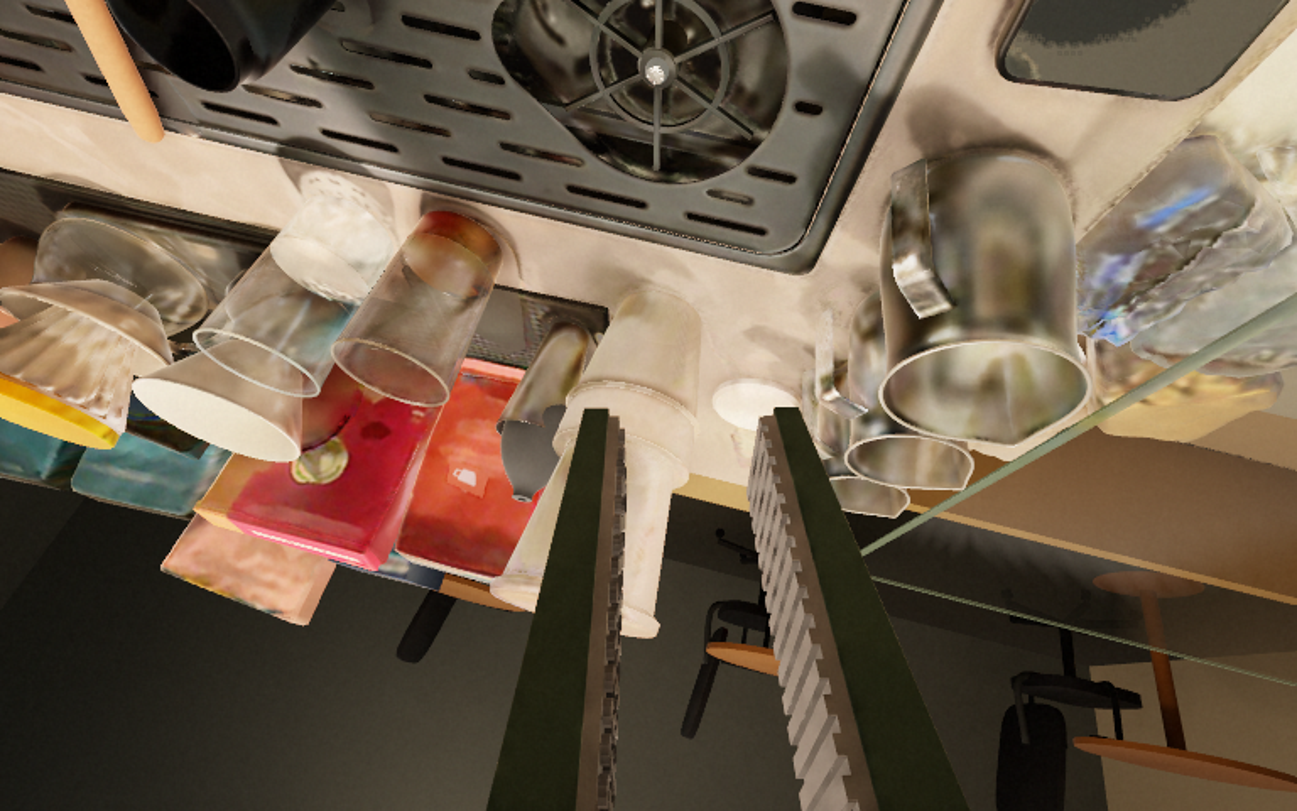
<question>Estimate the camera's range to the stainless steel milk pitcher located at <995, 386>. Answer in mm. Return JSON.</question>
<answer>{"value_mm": 253}</answer>
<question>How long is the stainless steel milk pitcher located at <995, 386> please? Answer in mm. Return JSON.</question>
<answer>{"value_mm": 122}</answer>
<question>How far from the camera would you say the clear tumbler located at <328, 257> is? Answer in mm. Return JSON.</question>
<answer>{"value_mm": 335}</answer>
